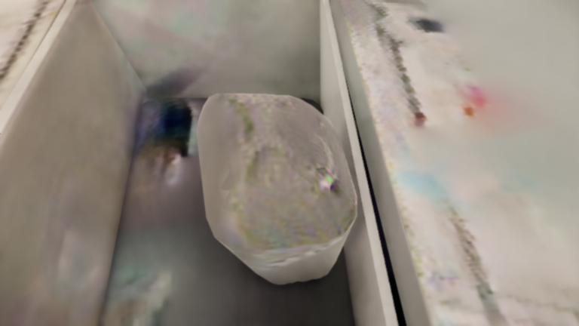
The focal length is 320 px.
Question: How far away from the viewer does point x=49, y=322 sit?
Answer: About 295 mm.

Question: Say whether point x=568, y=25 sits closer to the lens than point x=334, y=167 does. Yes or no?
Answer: No.

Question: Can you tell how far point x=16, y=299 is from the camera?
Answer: About 264 mm.

